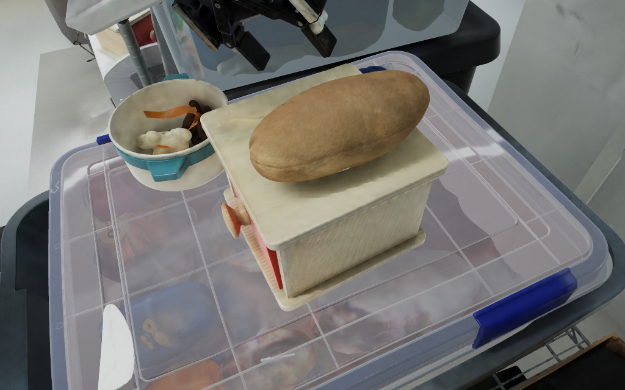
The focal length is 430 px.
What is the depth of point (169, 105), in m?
0.51
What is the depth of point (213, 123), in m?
0.36
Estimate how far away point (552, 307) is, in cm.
39.5
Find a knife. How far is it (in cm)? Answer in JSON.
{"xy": [112, 374], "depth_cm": 33.5}
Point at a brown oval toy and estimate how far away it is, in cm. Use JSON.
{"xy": [356, 122], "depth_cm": 27.9}
